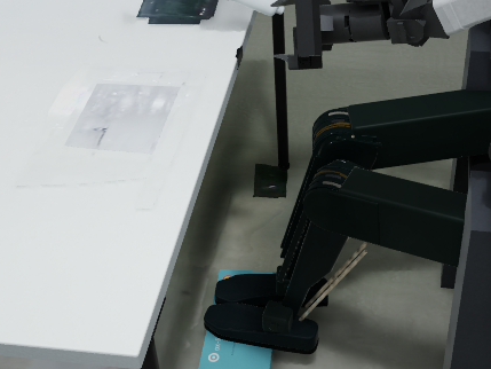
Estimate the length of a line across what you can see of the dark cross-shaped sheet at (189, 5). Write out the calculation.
True size ≈ 14.9 cm
Edge pixels: (141, 4), (216, 6)
Size in the image = √((216 − 141)² + (6 − 4)²) = 75 px
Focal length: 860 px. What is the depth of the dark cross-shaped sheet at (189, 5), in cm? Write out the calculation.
Distance = focal length × true size ÷ size in the image = 860 × 14.9 ÷ 75 = 170.9 cm
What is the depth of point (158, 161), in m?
1.330
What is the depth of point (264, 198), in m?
2.371
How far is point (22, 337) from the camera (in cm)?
107.5
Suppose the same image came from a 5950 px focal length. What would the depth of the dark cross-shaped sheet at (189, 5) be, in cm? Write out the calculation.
Distance = focal length × true size ÷ size in the image = 5950 × 14.9 ÷ 75 = 1182.1 cm
